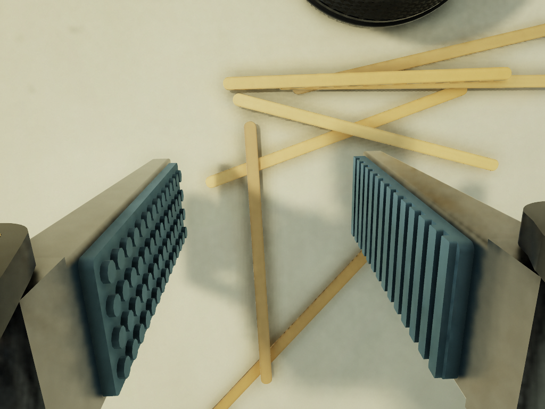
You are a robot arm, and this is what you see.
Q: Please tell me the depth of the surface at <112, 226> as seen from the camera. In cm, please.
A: roughly 6.5 cm
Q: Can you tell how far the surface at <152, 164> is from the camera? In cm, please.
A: roughly 10.3 cm
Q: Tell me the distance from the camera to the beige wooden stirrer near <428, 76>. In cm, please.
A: roughly 15.9 cm
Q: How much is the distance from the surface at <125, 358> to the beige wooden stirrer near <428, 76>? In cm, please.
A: roughly 14.5 cm
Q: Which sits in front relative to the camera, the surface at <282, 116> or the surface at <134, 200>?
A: the surface at <134, 200>
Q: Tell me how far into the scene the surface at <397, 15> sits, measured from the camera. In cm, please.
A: roughly 15.3 cm
